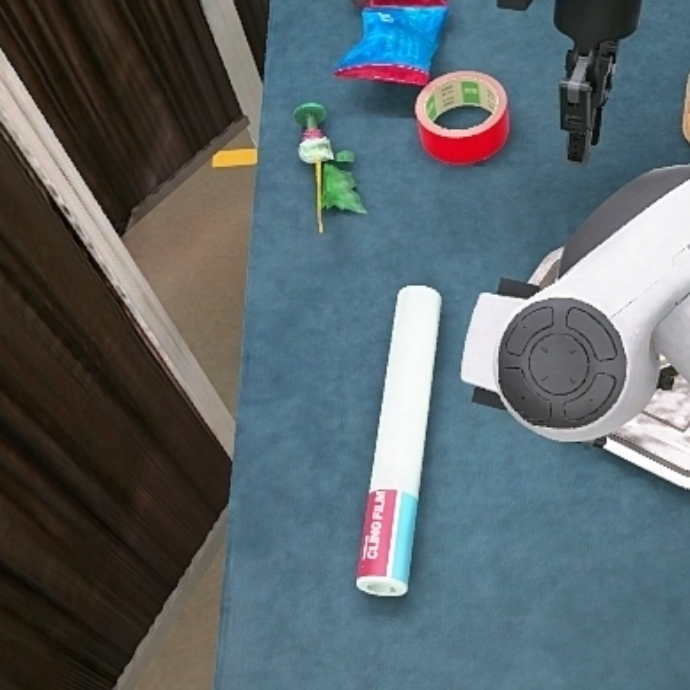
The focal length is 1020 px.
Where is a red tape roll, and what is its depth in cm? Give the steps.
Location: (462, 84)
Opposite edges: (458, 71), (465, 162)
Span in the image = sqrt((465 - 458)**2 + (162 - 71)**2) = 91 px
True span ~ 10.7 cm
Depth = focal length * true span / span in the image = 1020 * 10.7 / 91 = 119.9 cm
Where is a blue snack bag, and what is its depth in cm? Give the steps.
Location: (408, 25)
Opposite edges: (363, 27), (436, 48)
Span in the image = sqrt((436 - 363)**2 + (48 - 27)**2) = 76 px
True span ~ 8.9 cm
Depth = focal length * true span / span in the image = 1020 * 8.9 / 76 = 119.4 cm
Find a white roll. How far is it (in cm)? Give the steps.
Location: (399, 472)
Opposite edges: (380, 595), (419, 285)
Span in the image = sqrt((419 - 380)**2 + (595 - 285)**2) = 312 px
True span ~ 29.8 cm
Depth = focal length * true span / span in the image = 1020 * 29.8 / 312 = 97.4 cm
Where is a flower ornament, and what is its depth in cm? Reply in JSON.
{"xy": [314, 114], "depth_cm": 117.3}
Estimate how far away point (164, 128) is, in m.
1.807
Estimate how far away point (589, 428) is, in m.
0.527
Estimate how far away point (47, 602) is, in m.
1.194
